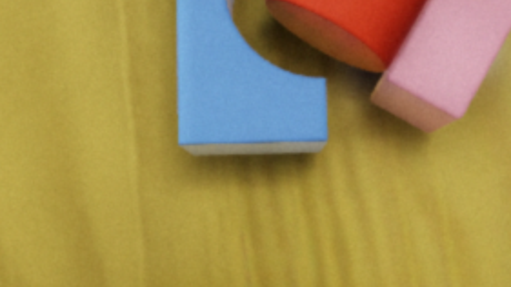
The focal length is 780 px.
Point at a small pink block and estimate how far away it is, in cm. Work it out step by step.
Location: (460, 4)
Opposite edges: (413, 25), (488, 67)
Size in pixels = √((488 - 413)² + (67 - 25)²) = 86 px
Real size ≈ 1.6 cm
Distance from the camera = focal length × real size / size in pixels = 780 × 1.6 / 86 = 14.5 cm
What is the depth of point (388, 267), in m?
0.168
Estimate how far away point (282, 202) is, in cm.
17.1
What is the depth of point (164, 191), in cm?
17.2
